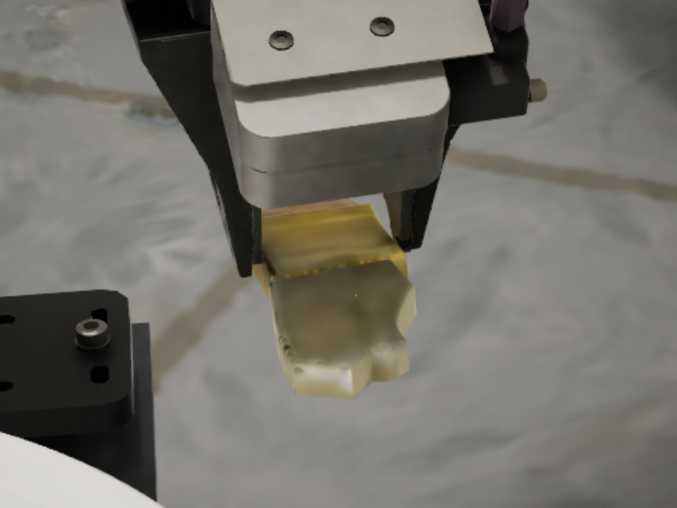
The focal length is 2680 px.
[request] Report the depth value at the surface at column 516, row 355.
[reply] Estimated at 1.29 m.
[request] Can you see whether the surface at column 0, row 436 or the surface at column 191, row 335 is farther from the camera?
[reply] The surface at column 191, row 335 is deeper.
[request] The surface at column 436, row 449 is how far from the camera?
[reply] The camera is 1.22 m from the surface at column 436, row 449.
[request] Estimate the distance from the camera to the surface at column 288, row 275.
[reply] 0.62 m from the camera.
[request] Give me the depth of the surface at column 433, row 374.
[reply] It's 1.28 m away.
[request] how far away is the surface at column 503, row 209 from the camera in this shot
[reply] Somewhere near 1.41 m.
